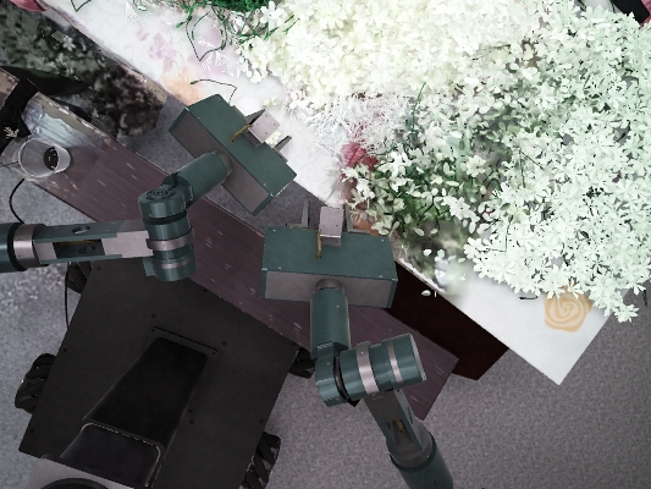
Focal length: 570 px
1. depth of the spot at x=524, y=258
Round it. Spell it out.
Ninety centimetres
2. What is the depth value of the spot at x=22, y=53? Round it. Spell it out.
One hundred fifty-seven centimetres
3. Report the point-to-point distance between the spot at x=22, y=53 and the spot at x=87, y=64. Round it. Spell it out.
Seventeen centimetres
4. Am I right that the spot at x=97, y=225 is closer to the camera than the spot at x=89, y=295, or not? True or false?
True
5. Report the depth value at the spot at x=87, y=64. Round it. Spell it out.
One hundred fifty-nine centimetres
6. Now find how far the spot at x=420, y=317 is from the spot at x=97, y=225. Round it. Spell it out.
Eighty centimetres
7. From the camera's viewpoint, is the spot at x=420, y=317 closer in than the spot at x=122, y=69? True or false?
True
